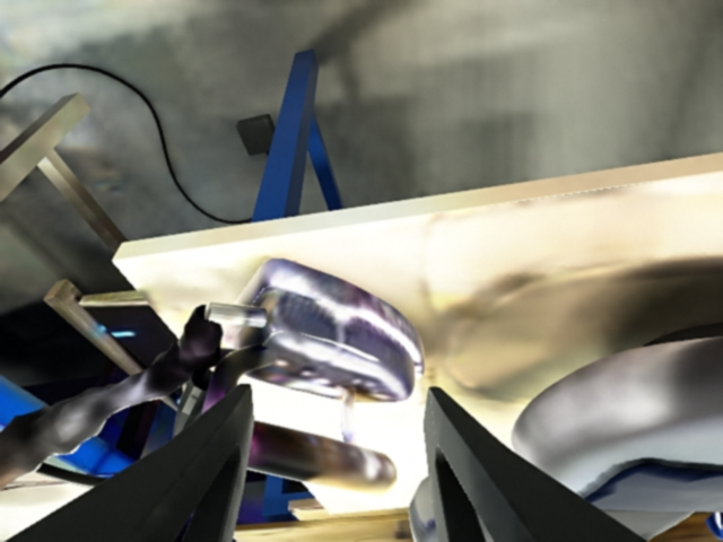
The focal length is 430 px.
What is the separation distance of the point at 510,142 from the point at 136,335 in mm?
929

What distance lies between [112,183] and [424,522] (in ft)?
3.50

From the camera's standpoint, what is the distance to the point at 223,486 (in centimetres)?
9.5

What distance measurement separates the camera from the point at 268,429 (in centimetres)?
26.9

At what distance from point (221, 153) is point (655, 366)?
1002 millimetres

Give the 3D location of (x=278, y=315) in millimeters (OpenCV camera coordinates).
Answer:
(-58, 31, 299)

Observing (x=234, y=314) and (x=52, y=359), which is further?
(x=52, y=359)

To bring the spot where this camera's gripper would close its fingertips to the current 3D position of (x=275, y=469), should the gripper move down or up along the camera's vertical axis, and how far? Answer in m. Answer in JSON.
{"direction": "down", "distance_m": 0.088}

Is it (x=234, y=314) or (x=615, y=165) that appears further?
(x=615, y=165)

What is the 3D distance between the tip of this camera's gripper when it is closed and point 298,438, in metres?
0.18

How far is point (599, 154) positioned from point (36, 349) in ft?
6.58

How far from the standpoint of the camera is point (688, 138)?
1047mm

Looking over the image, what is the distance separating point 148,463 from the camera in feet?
0.23

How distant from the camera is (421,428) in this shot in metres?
0.53

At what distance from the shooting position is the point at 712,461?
1.073 feet

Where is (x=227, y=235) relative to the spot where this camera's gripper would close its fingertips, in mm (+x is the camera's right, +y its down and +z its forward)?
(-94, -62, 204)

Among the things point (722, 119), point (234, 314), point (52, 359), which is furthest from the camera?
point (52, 359)

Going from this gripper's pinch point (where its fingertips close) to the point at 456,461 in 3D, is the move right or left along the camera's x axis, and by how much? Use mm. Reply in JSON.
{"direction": "right", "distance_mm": 25}

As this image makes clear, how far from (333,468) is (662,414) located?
21.9 centimetres

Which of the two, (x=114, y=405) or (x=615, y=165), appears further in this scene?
(x=615, y=165)

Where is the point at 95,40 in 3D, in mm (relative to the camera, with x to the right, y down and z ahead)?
(-541, -470, 867)

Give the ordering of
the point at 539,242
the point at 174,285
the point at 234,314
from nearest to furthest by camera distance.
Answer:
the point at 234,314 < the point at 539,242 < the point at 174,285

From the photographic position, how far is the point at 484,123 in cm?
101.0

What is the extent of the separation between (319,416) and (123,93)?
0.86 meters

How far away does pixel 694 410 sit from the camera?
0.28 metres

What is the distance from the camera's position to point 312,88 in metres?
0.80

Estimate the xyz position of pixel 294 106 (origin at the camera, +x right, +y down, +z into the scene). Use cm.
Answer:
(-11.0, -27.0, 69.9)
